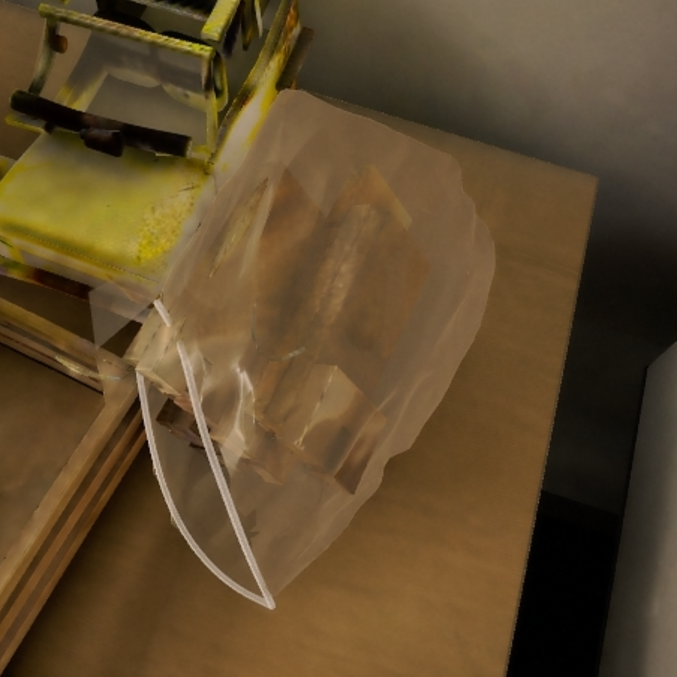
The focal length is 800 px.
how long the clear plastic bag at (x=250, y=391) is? 19.4 cm.
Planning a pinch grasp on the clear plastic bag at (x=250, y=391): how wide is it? 13.2 cm.
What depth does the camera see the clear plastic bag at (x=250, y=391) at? 28.6 cm.
